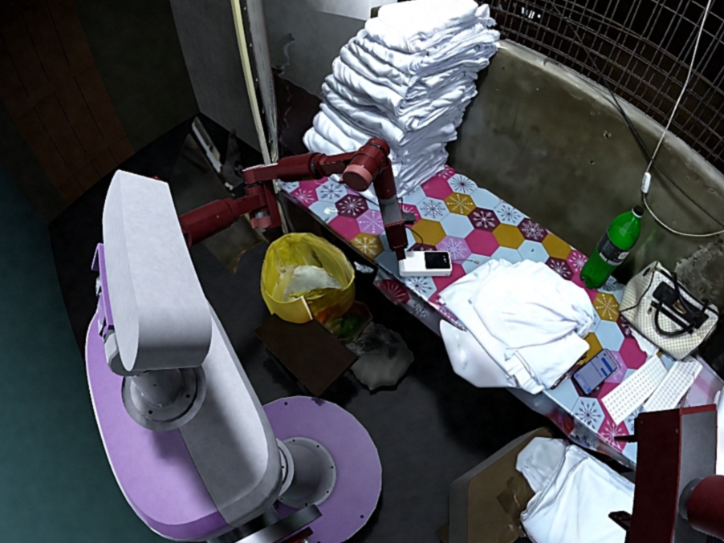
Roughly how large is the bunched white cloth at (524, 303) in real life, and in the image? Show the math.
True size ≈ 24.8 cm
Endpoints: (489, 281), (569, 333)
Size in the image = √((569 − 489)² + (333 − 281)²) = 95 px
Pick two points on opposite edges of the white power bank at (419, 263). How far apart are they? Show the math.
True size ≈ 14.3 cm
Endpoints: (399, 264), (450, 263)
Size in the image = √((450 − 399)² + (264 − 263)²) = 51 px
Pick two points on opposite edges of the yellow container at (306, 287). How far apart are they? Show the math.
True size ≈ 31.8 cm
Endpoints: (300, 323), (317, 236)
Size in the image = √((317 − 300)² + (323 − 236)²) = 89 px
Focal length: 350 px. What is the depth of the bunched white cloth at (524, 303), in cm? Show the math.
Distance = focal length × true size / size in the image = 350 × 24.8 / 95 = 91.4 cm
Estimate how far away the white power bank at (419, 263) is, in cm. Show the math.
Distance = focal length × true size / size in the image = 350 × 14.3 / 51 = 98.1 cm
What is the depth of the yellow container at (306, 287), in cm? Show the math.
Distance = focal length × true size / size in the image = 350 × 31.8 / 89 = 125.1 cm
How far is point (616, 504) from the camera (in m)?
0.770
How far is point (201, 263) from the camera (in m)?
1.795
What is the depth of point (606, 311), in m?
0.955
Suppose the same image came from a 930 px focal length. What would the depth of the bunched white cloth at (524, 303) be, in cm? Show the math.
Distance = focal length × true size / size in the image = 930 × 24.8 / 95 = 242.8 cm
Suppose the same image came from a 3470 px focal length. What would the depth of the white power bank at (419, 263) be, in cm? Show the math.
Distance = focal length × true size / size in the image = 3470 × 14.3 / 51 = 973.0 cm
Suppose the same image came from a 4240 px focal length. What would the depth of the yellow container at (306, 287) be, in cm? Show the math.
Distance = focal length × true size / size in the image = 4240 × 31.8 / 89 = 1515.0 cm
